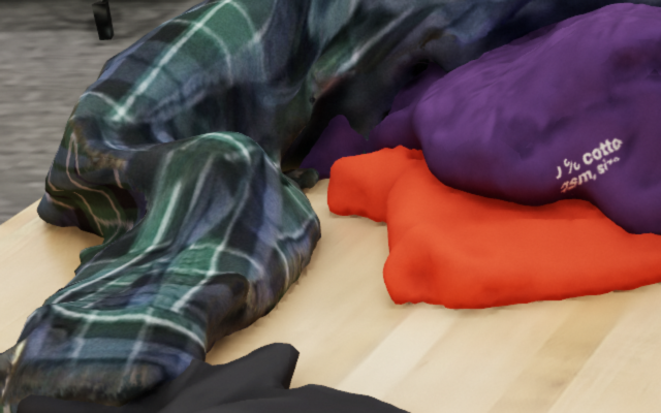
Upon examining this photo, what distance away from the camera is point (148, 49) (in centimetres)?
106.7

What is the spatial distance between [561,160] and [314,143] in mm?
216

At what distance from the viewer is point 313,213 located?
3.331ft

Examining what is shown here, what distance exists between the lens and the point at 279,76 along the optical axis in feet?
3.601

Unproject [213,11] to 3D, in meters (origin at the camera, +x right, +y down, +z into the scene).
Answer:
(-0.068, -0.113, 1.085)

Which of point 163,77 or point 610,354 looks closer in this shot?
point 610,354

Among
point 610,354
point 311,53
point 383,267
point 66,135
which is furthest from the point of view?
point 311,53

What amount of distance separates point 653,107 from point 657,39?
34 millimetres

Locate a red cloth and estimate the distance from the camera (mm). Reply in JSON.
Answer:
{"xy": [476, 257], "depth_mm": 921}

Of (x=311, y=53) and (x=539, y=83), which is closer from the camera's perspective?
(x=539, y=83)

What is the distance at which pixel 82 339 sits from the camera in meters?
0.866

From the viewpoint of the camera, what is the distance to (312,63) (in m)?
1.089

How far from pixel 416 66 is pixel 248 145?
0.428ft

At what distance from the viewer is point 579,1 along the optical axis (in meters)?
1.005

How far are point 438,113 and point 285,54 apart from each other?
0.140 m

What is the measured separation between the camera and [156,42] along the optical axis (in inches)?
42.14

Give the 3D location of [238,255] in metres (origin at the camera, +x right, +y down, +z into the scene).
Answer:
(-0.047, 0.025, 0.944)

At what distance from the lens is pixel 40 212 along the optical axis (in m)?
1.095
